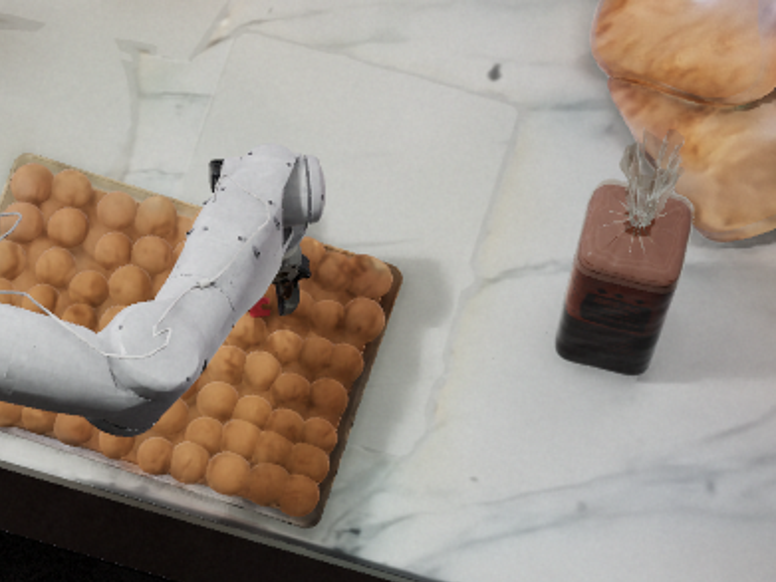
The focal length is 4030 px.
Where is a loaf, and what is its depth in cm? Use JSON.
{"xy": [602, 306], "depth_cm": 430.6}
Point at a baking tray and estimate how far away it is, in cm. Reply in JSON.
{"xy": [169, 479], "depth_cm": 437.2}
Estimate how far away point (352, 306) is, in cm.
444.2
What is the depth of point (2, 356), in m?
3.864
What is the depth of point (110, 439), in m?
4.368
